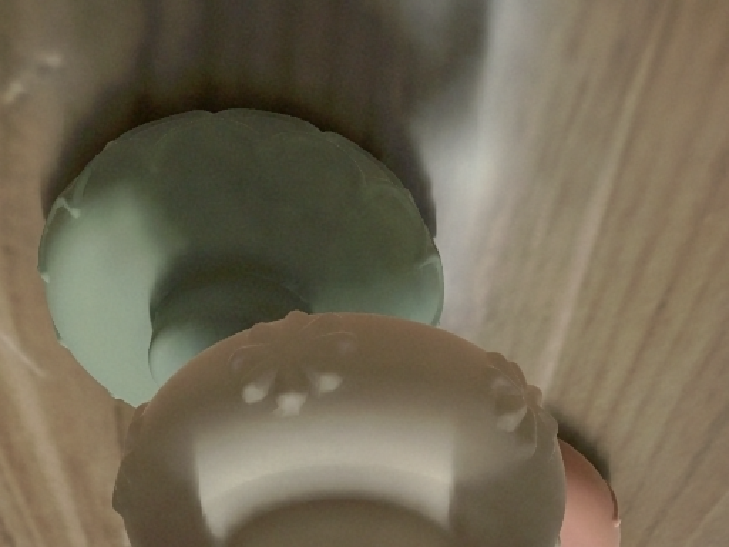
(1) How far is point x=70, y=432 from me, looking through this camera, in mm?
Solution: Somewhere near 173 mm.
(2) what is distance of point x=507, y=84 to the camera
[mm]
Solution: About 117 mm from the camera.
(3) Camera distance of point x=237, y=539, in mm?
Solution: 81 mm or so.
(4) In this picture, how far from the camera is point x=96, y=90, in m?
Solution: Close to 0.118 m.
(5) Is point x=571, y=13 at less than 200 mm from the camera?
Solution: yes
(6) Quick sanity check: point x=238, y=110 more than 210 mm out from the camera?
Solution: no
